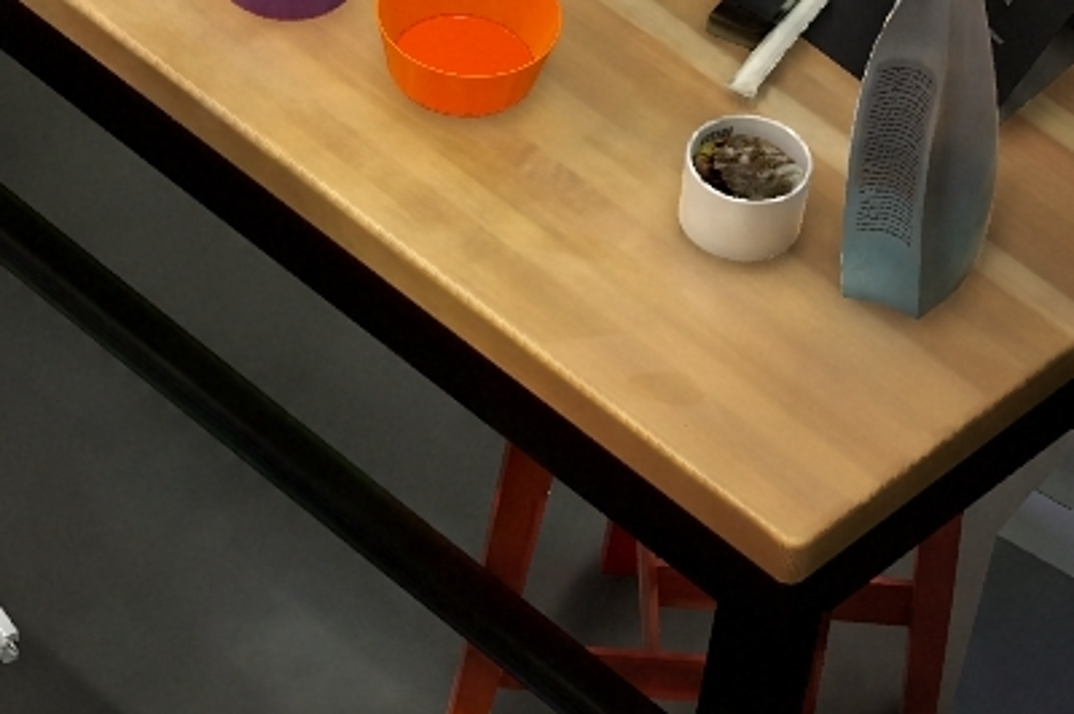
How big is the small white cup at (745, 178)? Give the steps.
True size ~ 9.6 cm
Edges: (729, 259), (758, 115)
Size in the image = sqrt((758 - 729)**2 + (259 - 115)**2) = 147 px
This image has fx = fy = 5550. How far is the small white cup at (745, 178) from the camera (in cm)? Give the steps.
Distance = focal length * true size / size in the image = 5550 * 9.6 / 147 = 362.4 cm
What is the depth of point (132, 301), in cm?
434.7
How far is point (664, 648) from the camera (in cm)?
456.6
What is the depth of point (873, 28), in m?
3.637
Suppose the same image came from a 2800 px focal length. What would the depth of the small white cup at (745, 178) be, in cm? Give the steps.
Distance = focal length * true size / size in the image = 2800 * 9.6 / 147 = 182.9 cm
